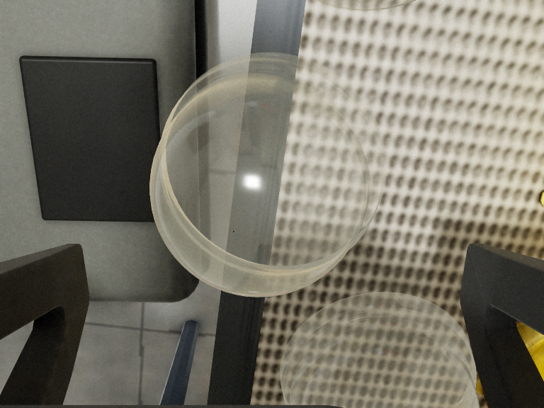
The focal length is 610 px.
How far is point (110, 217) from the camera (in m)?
0.749
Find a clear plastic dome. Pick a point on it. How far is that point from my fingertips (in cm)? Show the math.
Where the fingertips would meet: pixel (274, 271), depth ≈ 12.8 cm
Clear plastic dome: pixel (239, 140), depth ≈ 14.6 cm
Ahead = object depth - fingertip depth = 14.6 - 12.8 = 1.8 cm
Right of the fingertips ≈ -0.8 cm
Down from the fingertips ≈ -2.9 cm
Straight-line distance = sqrt(ahead^2 + right^2 + down^2) = sqrt(1.8^2 + (-0.8)^2 + (-2.9)^2) = 3.5 cm
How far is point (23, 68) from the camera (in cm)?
67.3
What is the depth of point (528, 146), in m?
0.191
